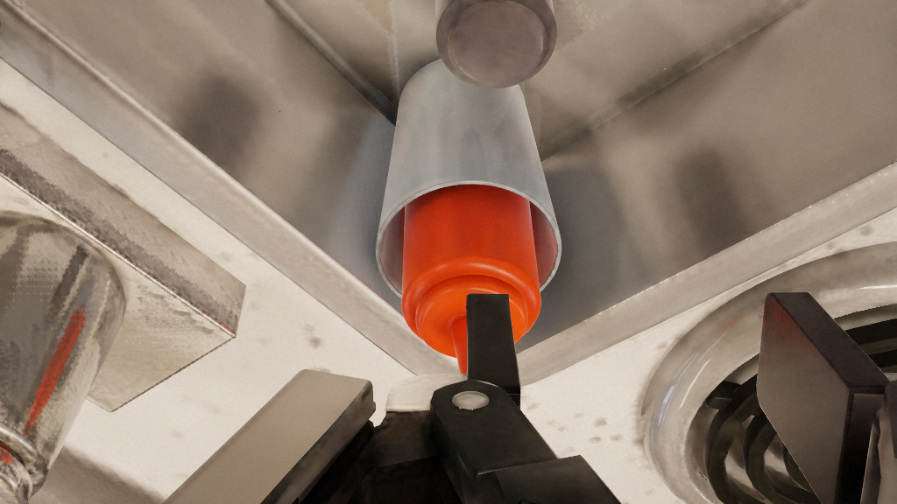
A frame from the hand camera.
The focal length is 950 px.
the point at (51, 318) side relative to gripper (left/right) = left
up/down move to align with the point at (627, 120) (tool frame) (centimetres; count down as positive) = -0.7
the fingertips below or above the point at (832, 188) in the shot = below
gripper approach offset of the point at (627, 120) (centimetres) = 13.2
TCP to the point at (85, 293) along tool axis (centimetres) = 3.9
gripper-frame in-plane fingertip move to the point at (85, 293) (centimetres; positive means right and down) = (-11.3, 1.0)
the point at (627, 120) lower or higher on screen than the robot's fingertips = higher
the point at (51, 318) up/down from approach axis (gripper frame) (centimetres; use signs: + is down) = 1.1
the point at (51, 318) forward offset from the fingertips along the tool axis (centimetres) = 2.8
